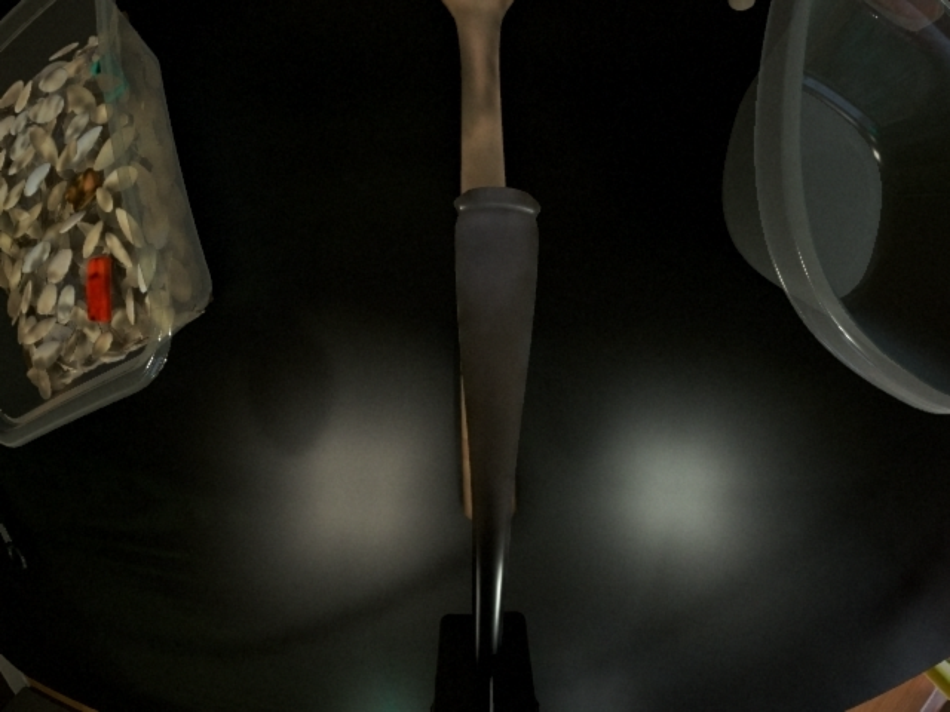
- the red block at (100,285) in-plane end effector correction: 0.146 m left, then 0.064 m up
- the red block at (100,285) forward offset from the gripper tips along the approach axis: 0.083 m
